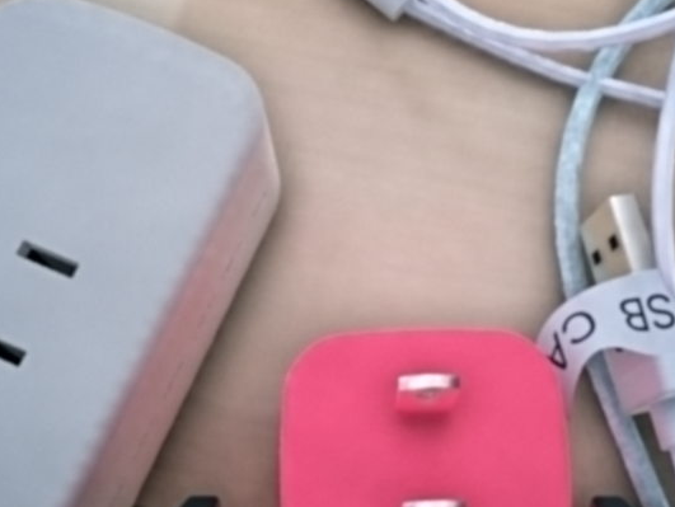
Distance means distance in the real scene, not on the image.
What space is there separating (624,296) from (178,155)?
63mm

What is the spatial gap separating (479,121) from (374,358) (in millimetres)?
64

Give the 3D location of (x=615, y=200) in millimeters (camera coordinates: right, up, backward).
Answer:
(40, 8, -157)

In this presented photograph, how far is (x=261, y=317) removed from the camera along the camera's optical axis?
0.559 feet

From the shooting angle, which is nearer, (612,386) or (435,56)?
(612,386)

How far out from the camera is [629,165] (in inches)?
6.93

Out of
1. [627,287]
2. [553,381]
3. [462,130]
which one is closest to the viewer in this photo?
[553,381]

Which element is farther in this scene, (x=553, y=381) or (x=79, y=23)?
(x=79, y=23)

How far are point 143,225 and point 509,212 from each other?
0.203 feet

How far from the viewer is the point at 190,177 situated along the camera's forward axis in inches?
5.66

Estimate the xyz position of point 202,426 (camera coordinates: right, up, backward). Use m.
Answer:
(-0.020, -0.026, -0.166)

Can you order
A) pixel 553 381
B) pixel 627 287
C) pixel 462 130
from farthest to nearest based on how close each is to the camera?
pixel 462 130
pixel 627 287
pixel 553 381

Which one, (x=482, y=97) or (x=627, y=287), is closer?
(x=627, y=287)

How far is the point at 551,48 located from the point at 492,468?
0.206ft

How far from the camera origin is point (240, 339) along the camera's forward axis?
0.17 meters

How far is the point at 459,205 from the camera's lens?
0.574ft

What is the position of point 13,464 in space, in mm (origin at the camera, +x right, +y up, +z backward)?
(-39, -25, -133)

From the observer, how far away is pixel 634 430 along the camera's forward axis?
16.0 centimetres

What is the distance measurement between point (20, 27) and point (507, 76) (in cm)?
7.8

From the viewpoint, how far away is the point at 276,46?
0.605 ft

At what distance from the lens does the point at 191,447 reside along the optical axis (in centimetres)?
16.5

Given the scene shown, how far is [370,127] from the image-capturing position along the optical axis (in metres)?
0.18
